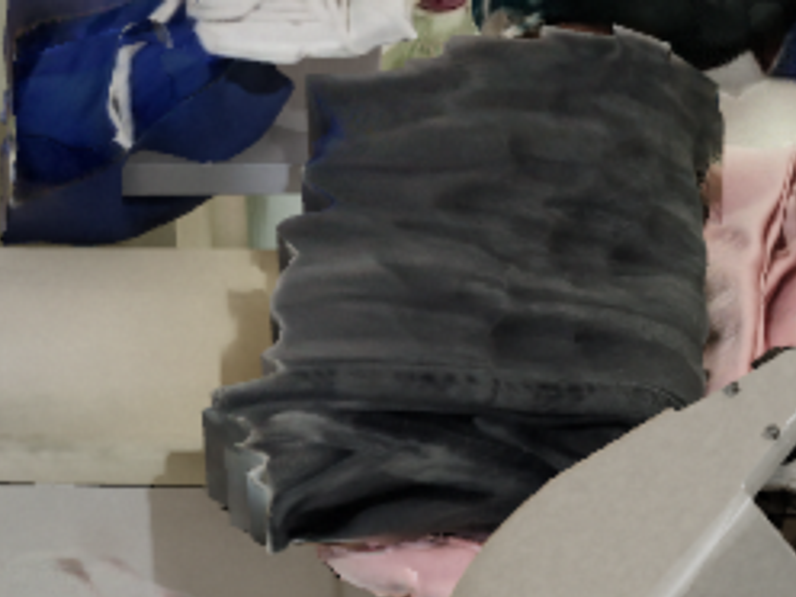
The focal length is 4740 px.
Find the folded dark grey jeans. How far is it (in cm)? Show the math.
Pixel: (460, 319)
Endpoints: (272, 290), (706, 290)
Apparent span = 706 - 272 = 434 px
Actual span ~ 20.0 cm
Distance from the camera = focal length * actual span / apparent span = 4740 * 20.0 / 434 = 218.4 cm
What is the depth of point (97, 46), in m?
2.265
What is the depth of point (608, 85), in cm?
222.7
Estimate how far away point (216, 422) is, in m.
2.144
